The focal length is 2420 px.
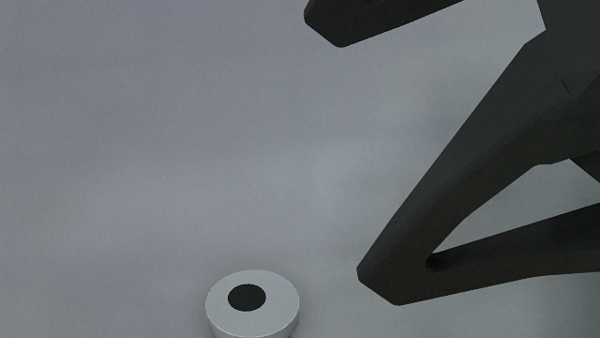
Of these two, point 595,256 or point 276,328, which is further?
point 276,328

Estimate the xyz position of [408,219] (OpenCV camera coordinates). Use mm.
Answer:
(23, 11, 517)

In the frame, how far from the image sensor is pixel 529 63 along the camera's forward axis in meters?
0.486

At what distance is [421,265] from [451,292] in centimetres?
1.2

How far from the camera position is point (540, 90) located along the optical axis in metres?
0.479

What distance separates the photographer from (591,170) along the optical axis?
19.82 inches

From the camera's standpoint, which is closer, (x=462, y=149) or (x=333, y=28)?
(x=462, y=149)

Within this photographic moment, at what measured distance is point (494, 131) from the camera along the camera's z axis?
0.492 metres

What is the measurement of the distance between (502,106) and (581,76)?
0.023 m

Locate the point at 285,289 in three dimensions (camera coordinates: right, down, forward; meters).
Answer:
(-0.004, 0.032, 0.640)

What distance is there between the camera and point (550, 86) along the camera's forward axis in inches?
18.81

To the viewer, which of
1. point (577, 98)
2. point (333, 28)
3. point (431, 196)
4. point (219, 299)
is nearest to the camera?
point (577, 98)

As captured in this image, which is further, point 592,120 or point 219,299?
point 219,299

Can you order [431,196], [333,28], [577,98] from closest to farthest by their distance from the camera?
1. [577,98]
2. [431,196]
3. [333,28]

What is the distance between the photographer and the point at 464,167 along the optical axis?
500mm

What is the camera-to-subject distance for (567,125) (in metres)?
0.479

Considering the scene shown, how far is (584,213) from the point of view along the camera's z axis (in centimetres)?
52.6

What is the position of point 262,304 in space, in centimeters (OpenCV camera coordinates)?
(-1.0, 3.6, 63.6)

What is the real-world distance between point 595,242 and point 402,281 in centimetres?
4.4

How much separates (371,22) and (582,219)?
3.83 inches

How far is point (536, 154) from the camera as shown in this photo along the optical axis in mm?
490

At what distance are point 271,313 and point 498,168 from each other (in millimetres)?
151
